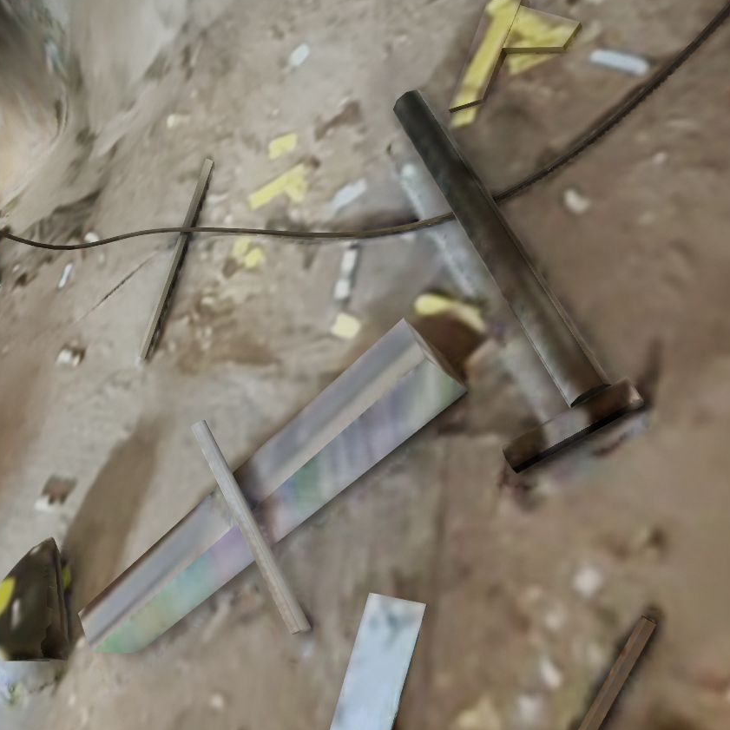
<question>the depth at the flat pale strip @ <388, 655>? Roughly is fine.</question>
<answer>Roughly 49 cm.</answer>
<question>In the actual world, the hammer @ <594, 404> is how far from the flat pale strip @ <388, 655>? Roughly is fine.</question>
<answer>About 20 cm.</answer>
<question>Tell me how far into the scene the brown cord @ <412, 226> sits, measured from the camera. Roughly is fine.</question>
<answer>It's roughly 56 cm from the lens.</answer>
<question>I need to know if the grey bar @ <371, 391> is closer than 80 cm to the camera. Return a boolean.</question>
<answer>true</answer>
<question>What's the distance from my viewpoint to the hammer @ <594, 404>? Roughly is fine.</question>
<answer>Its depth is about 45 cm.</answer>
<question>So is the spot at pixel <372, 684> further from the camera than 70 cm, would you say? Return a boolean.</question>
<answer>false</answer>
